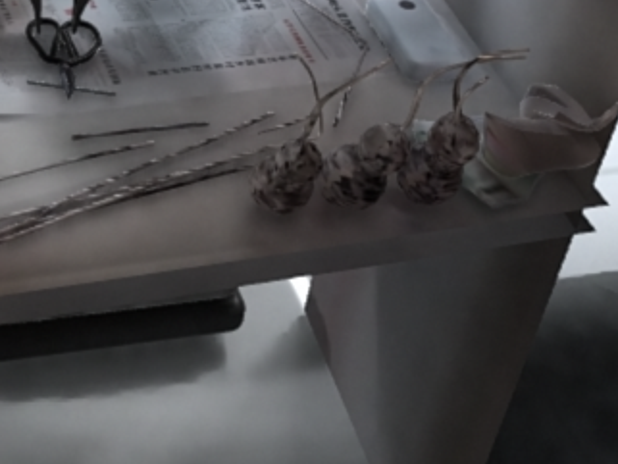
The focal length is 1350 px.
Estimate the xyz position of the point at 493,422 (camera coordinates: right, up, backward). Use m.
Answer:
(0.224, -0.232, -1.720)

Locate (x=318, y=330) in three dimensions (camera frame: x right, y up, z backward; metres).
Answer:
(0.015, -0.162, -2.283)

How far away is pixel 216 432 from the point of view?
210.9cm

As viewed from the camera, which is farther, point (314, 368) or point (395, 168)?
point (314, 368)

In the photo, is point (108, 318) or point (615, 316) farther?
point (615, 316)

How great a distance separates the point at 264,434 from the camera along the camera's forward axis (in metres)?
2.124

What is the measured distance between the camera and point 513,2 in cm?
157.8

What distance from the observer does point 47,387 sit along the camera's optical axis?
2.109m

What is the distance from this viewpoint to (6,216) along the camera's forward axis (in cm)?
128.5

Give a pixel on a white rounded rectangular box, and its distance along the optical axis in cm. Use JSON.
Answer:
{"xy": [420, 25], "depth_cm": 163.6}

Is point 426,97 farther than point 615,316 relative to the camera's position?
No

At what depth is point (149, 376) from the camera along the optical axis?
2.166 m

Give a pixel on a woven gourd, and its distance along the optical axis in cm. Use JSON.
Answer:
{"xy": [426, 187], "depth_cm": 138.1}

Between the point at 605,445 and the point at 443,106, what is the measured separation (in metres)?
0.888

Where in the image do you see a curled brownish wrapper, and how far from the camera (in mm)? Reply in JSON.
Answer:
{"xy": [545, 145], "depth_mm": 1407}

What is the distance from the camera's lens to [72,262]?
1261 mm

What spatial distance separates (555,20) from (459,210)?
24.9 cm

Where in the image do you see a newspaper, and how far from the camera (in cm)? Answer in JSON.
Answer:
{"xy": [143, 10], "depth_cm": 160.4}

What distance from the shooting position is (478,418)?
175.8cm

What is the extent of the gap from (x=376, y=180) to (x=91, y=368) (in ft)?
3.073

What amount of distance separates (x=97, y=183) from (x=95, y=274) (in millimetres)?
120
